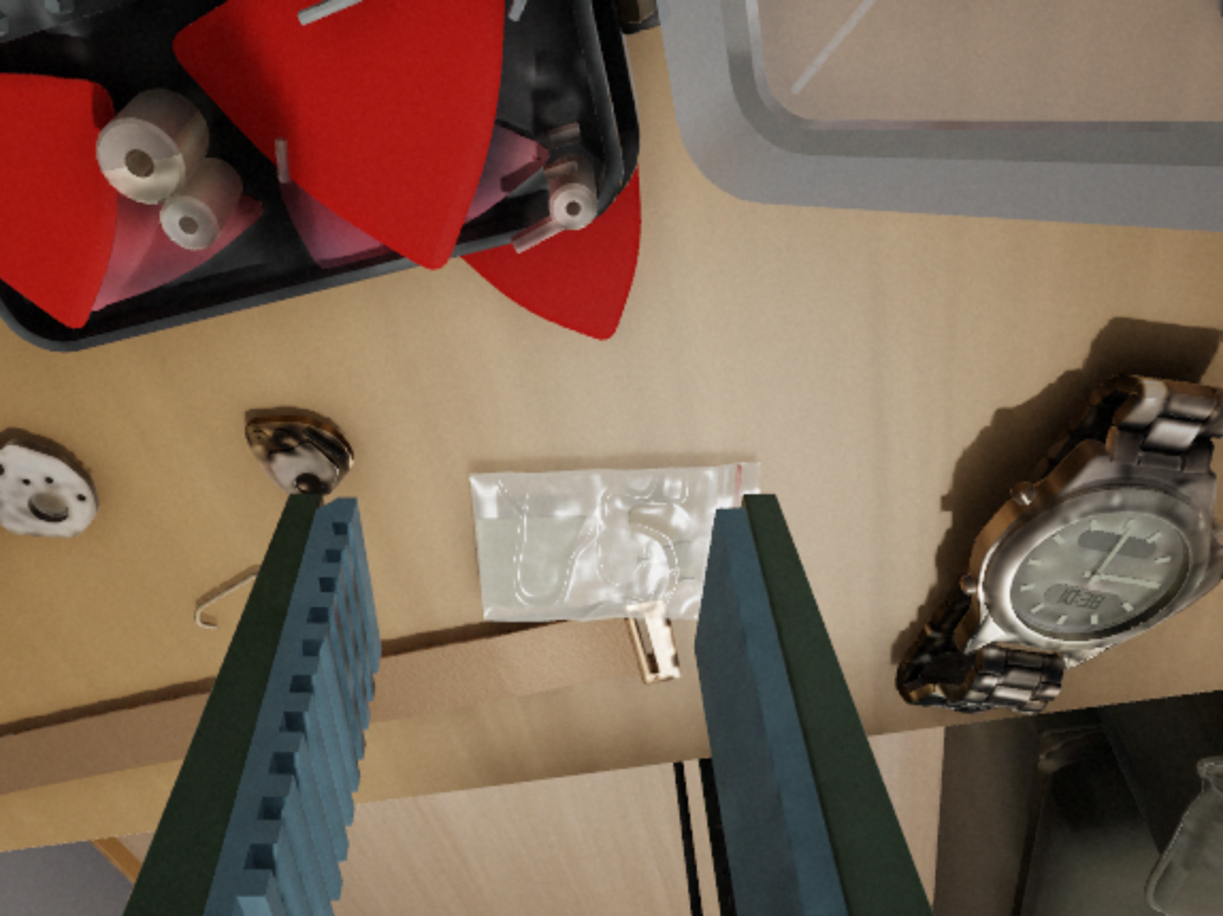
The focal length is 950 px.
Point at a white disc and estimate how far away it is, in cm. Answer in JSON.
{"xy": [7, 497], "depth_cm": 19.7}
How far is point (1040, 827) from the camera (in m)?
1.159
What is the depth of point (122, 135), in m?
0.107
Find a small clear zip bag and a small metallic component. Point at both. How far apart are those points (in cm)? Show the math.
Small clear zip bag: pixel (550, 561), depth ~ 20.4 cm
Small metallic component: pixel (295, 465), depth ~ 19.1 cm
Gap across the image ~ 5.5 cm
Depth gap = 20.4 - 19.1 = 1.3 cm
Straight-line distance = sqrt(gap across the image**2 + depth gap**2) = sqrt(5.5**2 + 1.3**2) = 5.7 cm
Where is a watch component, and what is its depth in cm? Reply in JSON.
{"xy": [670, 672], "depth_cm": 23.2}
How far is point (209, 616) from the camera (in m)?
0.225
